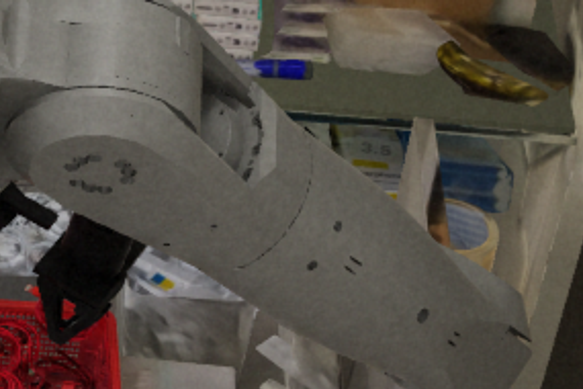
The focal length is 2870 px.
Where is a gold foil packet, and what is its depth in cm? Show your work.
Location: (483, 78)
Opposite edges: (435, 54), (530, 106)
Apparent size = √((530 − 435)² + (106 − 54)²) = 108 px
Physical size ≈ 10.4 cm
Depth = focal length × physical size ÷ apparent size = 2870 × 10.4 ÷ 108 = 276.4 cm
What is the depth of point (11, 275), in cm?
276.4
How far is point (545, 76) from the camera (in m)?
2.751
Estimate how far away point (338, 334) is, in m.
1.913
